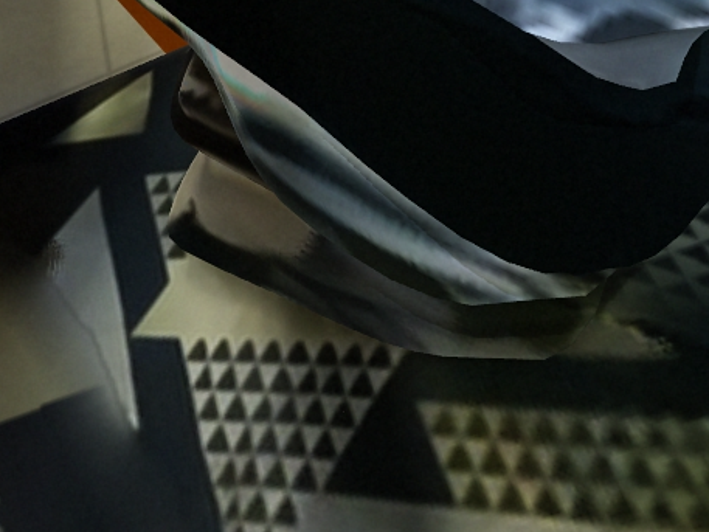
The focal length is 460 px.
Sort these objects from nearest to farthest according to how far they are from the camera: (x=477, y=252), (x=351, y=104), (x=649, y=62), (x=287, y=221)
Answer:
1. (x=649, y=62)
2. (x=351, y=104)
3. (x=477, y=252)
4. (x=287, y=221)

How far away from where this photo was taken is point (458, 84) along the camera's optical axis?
12.5 cm

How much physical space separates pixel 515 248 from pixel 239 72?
0.128 m

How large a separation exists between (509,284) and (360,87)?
0.085 metres

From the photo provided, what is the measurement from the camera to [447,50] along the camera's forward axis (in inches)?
4.93

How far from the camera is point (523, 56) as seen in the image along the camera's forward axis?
12.7 cm

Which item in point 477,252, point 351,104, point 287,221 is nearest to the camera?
point 351,104

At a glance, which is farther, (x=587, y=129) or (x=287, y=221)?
(x=287, y=221)

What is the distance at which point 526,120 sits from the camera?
5.00 inches

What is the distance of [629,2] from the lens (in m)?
0.097

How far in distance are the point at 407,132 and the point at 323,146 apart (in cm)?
4.0

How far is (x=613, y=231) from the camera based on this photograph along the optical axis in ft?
0.433

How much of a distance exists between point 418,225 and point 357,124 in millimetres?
40

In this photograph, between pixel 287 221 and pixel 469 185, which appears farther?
pixel 287 221

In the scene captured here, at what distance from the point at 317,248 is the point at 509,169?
140mm

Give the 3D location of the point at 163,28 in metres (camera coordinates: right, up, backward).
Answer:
(-0.174, 0.218, -0.421)

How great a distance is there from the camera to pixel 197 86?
0.799 ft

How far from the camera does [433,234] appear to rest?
158mm

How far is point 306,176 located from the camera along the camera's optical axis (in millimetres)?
166

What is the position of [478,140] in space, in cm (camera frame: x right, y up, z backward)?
(3.4, 3.5, -12.8)

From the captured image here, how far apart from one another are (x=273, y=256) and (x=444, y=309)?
0.323ft

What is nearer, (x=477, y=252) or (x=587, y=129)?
(x=587, y=129)

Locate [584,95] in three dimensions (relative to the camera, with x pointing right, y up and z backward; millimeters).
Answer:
(65, 48, -130)
